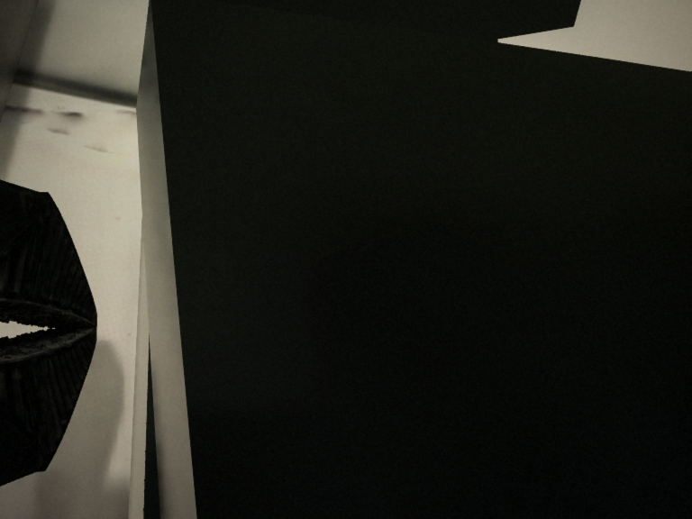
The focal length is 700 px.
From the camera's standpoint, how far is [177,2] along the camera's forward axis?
0.816ft

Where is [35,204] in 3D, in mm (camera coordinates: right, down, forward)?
(-68, -12, 151)

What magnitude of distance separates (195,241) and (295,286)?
0.097 feet

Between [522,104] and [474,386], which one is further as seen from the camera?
[522,104]

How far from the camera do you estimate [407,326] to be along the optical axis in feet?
0.63

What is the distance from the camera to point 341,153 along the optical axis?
22.6 centimetres

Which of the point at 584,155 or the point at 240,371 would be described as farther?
the point at 584,155

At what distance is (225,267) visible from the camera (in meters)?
0.18

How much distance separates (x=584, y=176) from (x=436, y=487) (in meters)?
0.14

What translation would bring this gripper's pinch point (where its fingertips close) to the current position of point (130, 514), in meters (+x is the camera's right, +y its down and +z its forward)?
(0.000, 0.073, 0.053)

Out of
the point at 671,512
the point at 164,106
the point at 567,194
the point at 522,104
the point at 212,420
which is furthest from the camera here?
the point at 522,104

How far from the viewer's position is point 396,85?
0.849 ft

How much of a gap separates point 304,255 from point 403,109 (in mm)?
83

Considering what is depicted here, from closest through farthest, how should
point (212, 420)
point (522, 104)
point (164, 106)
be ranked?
point (212, 420) → point (164, 106) → point (522, 104)

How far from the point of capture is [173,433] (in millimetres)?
175

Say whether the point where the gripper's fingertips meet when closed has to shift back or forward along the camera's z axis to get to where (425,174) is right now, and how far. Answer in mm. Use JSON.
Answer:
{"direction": "forward", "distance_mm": 35}

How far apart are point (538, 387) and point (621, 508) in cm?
3.6

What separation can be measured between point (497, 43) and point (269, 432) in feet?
0.69

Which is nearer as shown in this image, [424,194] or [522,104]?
[424,194]

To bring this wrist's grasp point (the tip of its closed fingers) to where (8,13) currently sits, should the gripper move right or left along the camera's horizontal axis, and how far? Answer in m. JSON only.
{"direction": "left", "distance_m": 0.089}

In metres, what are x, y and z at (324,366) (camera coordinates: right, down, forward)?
(-0.005, 0.027, 0.175)

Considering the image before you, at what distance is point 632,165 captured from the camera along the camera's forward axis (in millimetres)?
273

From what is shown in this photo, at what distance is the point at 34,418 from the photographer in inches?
5.88

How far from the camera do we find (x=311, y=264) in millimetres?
194

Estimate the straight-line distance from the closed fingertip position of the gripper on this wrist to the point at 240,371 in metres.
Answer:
0.06

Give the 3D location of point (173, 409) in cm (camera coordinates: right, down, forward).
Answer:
(-4.4, 3.8, 17.6)

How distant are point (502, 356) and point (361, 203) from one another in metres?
0.06
